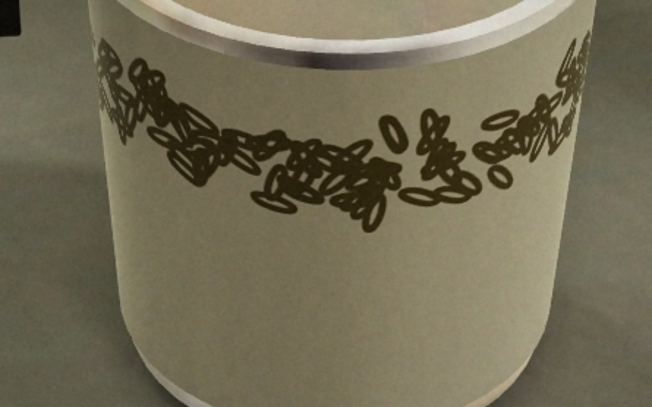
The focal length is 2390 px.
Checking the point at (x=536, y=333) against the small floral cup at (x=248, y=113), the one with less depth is the small floral cup at (x=248, y=113).
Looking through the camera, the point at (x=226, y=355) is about 314 millimeters away.
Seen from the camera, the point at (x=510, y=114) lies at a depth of 293 millimeters.
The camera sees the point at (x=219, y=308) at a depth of 310 millimeters.
